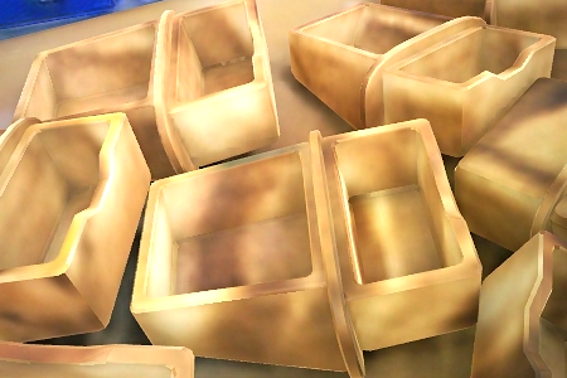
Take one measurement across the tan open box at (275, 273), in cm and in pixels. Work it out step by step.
True size ~ 8.5 cm
Edges: (135, 318), (461, 215)
Size in pixels = sqrt((461 - 135)**2 + (318 - 215)**2) = 342 px
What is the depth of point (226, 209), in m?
0.19
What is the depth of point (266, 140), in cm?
20.4
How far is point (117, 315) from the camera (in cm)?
17.5
